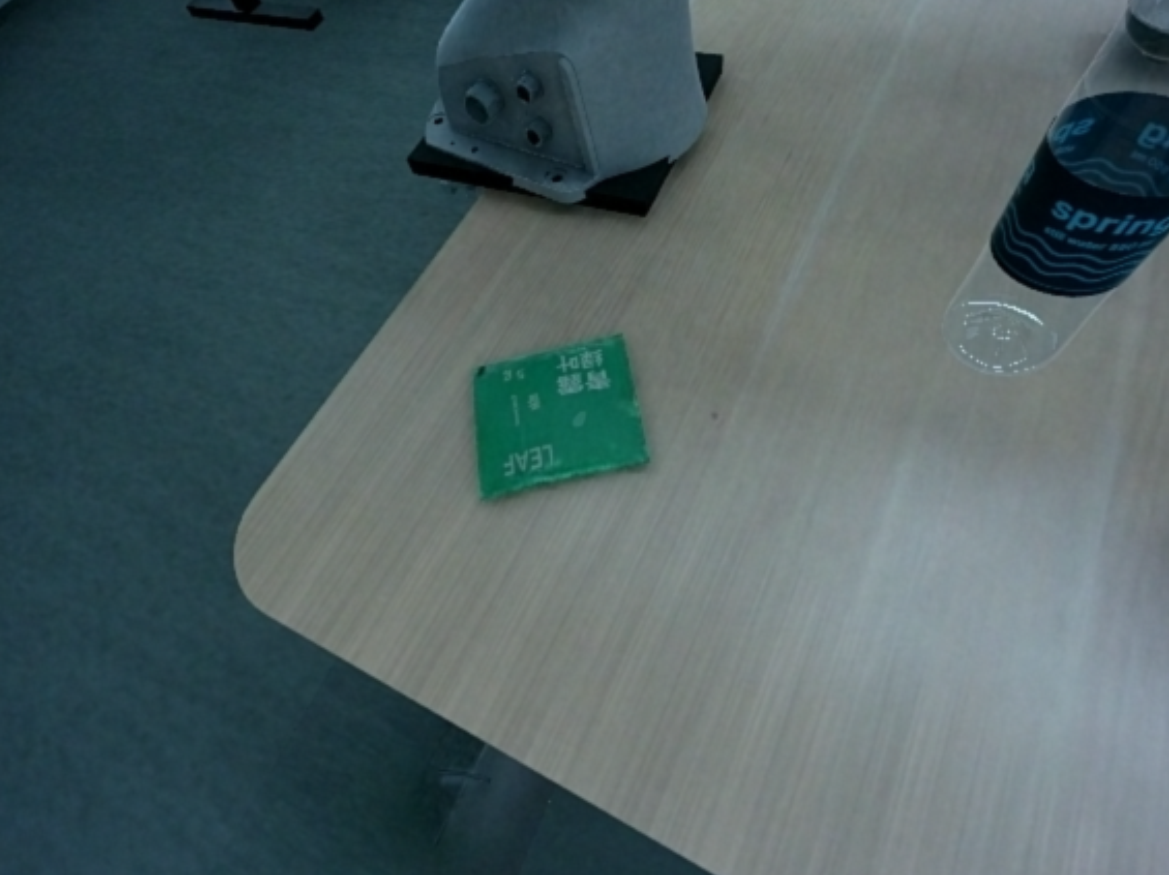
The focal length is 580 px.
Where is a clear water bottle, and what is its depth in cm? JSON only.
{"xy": [1112, 137], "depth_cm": 21.4}
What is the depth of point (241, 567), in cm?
34.2
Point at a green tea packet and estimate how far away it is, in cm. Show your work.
Pixel: (549, 435)
Endpoints: (476, 434), (637, 397)
Apparent size = sqrt((637 - 476)**2 + (434 - 397)**2) = 165 px
Actual size ~ 9.9 cm
Depth = focal length * actual size / apparent size = 580 * 9.9 / 165 = 34.8 cm
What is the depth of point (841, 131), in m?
0.429
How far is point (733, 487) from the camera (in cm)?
32.0
